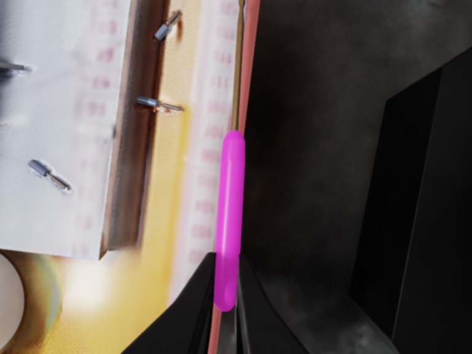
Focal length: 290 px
Operator: Forward distance along the tool axis, fingertips to the small connector at (x=39, y=168)? (Unit: centimetres) Number only.
Robot: 1.0
Operator: Based on this wrist cam shot, is the small connector at (x=39, y=168) left of where the TCP is now?
Robot: yes
Operator: According to the camera on the gripper, do we move up or down to point at the small connector at (x=39, y=168)?
Robot: up
